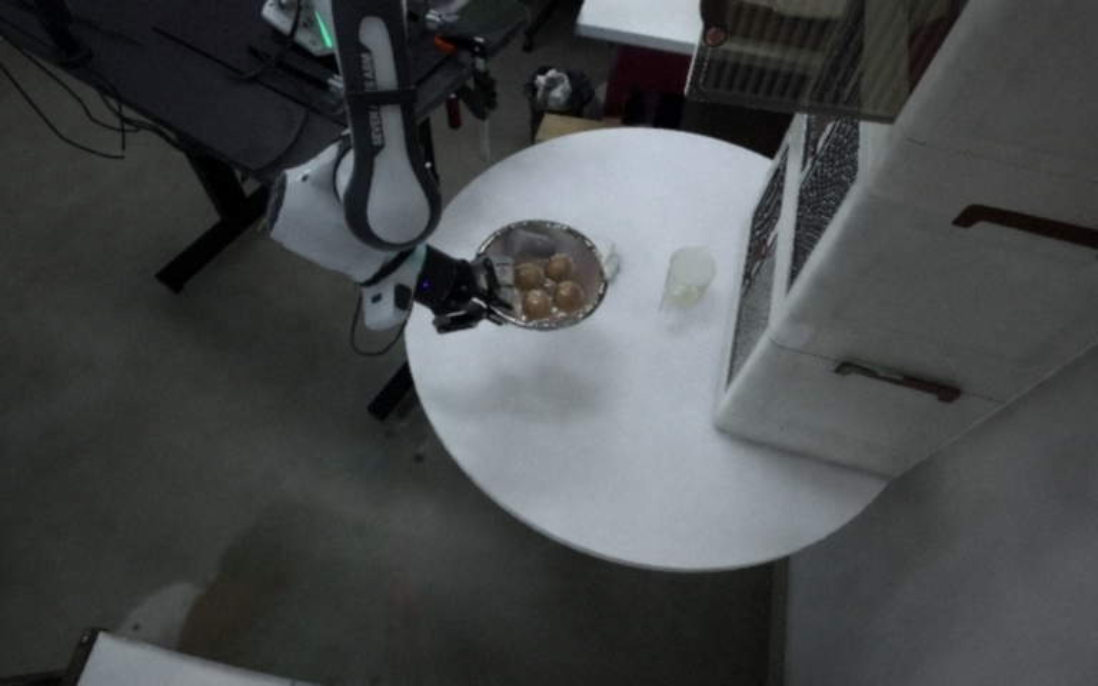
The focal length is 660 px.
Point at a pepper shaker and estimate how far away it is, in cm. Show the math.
Location: (532, 243)
Edges: (507, 243), (555, 246)
Size in the image = sqrt((555 - 507)^2 + (246 - 243)^2) = 48 px
Physical size: about 7.4 cm
Distance from the camera = focal length * physical size / size in the image = 660 * 7.4 / 48 = 101.8 cm
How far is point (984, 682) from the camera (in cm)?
82.9
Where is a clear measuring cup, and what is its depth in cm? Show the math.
Location: (688, 286)
Edges: (683, 308), (697, 247)
Size in the image = sqrt((697 - 683)^2 + (308 - 247)^2) = 63 px
Physical size: about 10.8 cm
Distance from the camera = focal length * physical size / size in the image = 660 * 10.8 / 63 = 113.1 cm
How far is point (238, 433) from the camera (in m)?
1.80
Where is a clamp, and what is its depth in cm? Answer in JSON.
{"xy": [483, 103], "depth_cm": 120.9}
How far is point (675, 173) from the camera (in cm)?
134.7
